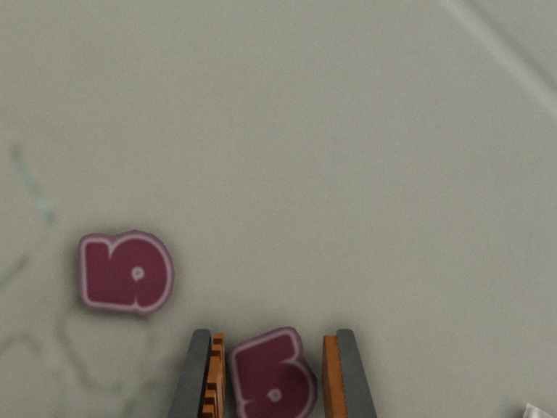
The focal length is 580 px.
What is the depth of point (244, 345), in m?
0.14
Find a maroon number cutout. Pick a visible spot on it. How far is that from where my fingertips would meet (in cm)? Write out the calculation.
Where the fingertips would meet: at (273, 356), depth ≈ 14.0 cm
Maroon number cutout: at (264, 361), depth ≈ 14.3 cm
Ahead = object depth - fingertip depth = 14.3 - 14.0 = 0.3 cm
Right of the fingertips ≈ -0.2 cm
Down from the fingertips ≈ 0.2 cm
Total distance = sqrt(ahead^2 + right^2 + down^2) = sqrt(0.3^2 + (-0.2)^2 + 0.2^2) = 0.4 cm
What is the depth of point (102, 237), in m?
0.15
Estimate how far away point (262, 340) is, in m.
0.14
